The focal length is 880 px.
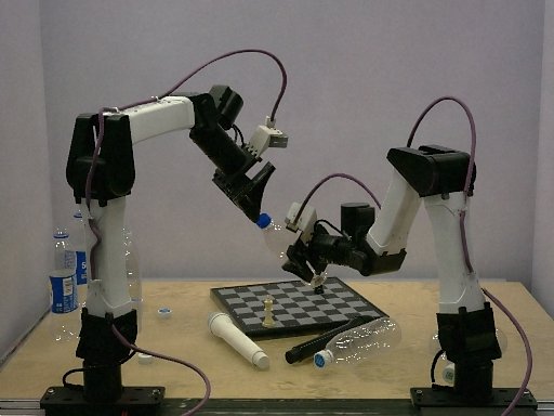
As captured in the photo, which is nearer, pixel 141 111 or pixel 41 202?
pixel 141 111

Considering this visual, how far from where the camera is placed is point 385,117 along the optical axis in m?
2.143

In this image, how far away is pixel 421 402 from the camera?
55.75 inches

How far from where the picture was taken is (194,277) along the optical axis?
2.242m

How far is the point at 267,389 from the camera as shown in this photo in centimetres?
154.1

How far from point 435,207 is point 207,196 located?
88.4 cm

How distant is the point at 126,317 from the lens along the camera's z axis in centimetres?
143.0

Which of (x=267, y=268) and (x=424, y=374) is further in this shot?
(x=267, y=268)

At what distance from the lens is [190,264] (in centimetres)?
223.5

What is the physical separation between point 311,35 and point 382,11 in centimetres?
17.8

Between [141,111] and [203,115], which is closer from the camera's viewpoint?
[141,111]

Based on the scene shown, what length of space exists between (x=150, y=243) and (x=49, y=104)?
424 mm

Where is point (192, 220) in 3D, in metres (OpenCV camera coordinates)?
(-0.214, 0.031, 2.211)

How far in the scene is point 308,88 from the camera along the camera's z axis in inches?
83.98

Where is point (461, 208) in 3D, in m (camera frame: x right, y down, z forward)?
(0.299, 0.001, 1.424)

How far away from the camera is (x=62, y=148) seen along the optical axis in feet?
7.158

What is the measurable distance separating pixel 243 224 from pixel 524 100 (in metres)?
0.750
